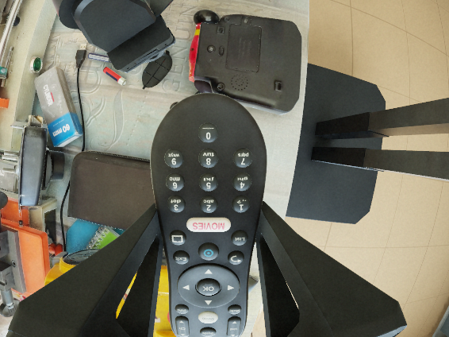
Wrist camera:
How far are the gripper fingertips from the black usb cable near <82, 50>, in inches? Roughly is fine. 14
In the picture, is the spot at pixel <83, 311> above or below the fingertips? below
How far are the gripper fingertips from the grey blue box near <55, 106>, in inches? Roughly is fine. 13
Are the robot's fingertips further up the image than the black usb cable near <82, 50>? no
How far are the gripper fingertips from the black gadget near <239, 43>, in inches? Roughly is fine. 11
